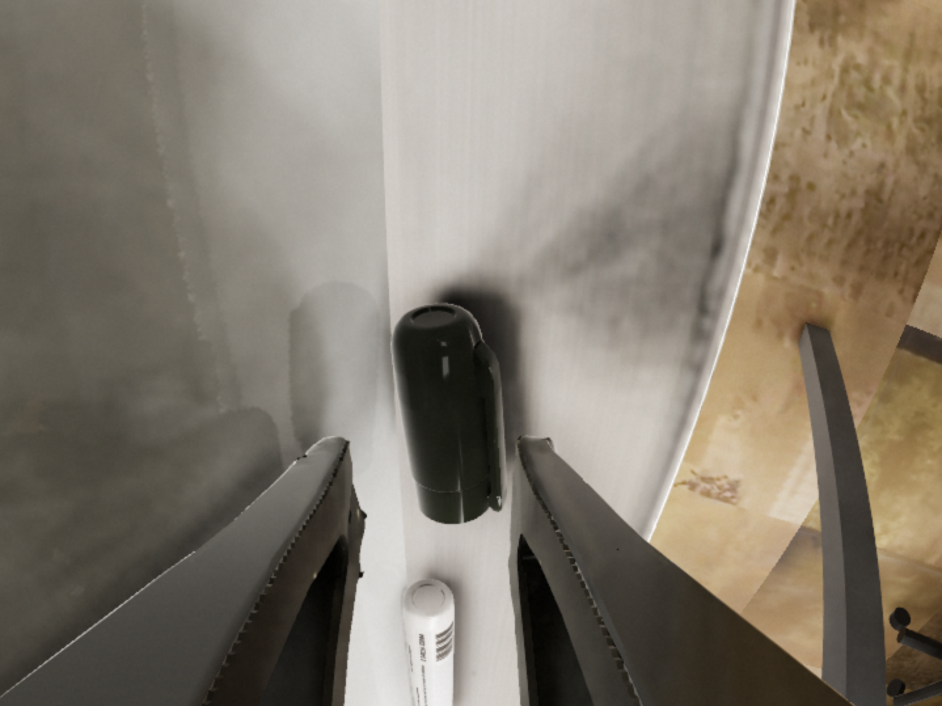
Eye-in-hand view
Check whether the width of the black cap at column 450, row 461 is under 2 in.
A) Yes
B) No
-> A)
